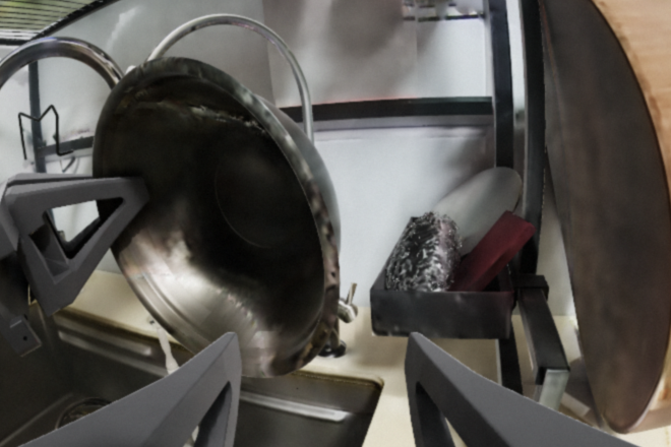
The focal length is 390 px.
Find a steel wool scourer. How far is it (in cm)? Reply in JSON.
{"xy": [421, 249], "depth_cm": 27.7}
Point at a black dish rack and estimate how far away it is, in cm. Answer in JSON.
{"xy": [533, 197], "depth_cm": 24.8}
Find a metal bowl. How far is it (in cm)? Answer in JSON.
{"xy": [216, 246], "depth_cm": 23.2}
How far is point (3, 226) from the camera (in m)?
0.124
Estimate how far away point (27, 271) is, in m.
0.150
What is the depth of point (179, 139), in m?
0.205
